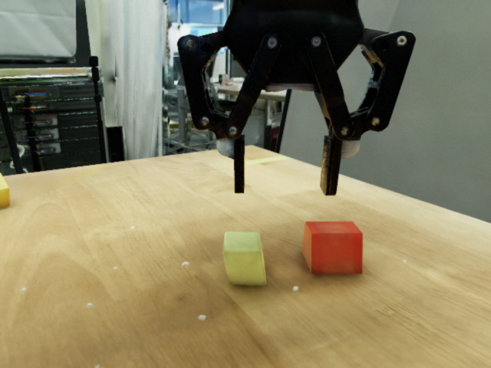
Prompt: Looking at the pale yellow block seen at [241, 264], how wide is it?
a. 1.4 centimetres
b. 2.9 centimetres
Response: b

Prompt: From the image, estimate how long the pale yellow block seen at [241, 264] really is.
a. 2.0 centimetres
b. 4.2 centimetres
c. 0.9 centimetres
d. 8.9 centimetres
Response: b

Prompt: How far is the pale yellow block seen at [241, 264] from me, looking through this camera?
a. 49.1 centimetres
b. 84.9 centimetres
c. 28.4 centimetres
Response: c

